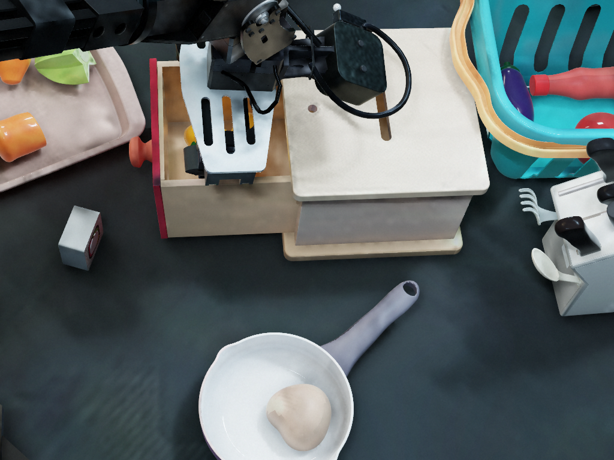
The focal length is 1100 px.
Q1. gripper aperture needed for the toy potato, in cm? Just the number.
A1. 4.5

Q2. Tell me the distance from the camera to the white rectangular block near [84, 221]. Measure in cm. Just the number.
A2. 86.0

